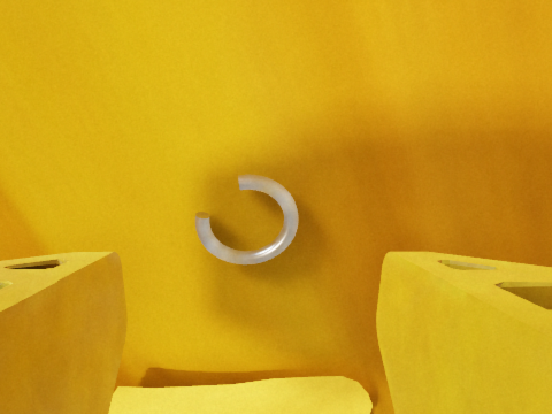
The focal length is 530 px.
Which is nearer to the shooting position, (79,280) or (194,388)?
(79,280)

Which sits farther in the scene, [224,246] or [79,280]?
[224,246]

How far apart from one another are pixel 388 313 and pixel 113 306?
38 millimetres

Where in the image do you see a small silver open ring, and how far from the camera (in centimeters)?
(260,255), 10.2 centimeters

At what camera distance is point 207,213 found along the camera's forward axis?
99 millimetres

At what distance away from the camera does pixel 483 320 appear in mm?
46

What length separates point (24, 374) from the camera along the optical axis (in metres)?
0.04

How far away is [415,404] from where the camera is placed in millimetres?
63

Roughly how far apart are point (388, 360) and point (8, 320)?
0.05 metres

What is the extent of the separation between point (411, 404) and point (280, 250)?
0.04m

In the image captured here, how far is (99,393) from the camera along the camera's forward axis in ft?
0.22

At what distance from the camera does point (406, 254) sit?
69mm

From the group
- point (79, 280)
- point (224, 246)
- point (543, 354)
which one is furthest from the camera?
point (224, 246)

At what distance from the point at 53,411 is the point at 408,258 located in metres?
0.04

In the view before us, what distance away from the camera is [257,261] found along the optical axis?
0.335 feet

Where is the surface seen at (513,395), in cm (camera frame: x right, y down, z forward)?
(1.8, 1.4, 4.1)

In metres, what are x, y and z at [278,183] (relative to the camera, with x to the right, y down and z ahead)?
(0.000, -0.004, 0.097)

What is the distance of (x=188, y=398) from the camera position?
11.3cm
